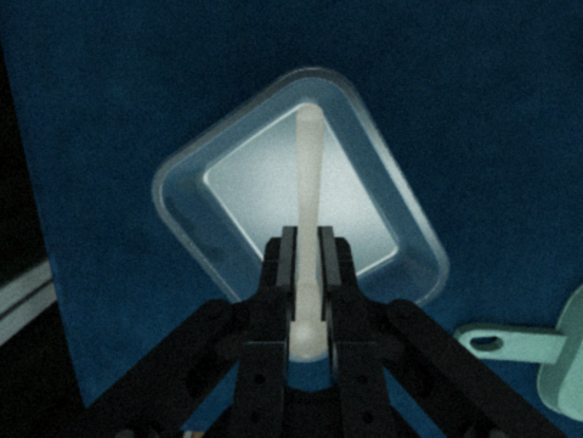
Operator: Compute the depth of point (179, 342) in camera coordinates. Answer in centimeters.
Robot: That's 9.8 centimeters.
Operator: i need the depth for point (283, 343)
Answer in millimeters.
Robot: Roughly 92 millimeters.
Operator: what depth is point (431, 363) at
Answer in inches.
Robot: About 3.5 inches.
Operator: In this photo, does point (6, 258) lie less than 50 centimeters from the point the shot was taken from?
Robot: yes
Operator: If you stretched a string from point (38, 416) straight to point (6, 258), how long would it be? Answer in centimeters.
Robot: roughly 16.7 centimeters
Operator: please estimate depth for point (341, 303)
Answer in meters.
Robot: Approximately 0.107 meters.
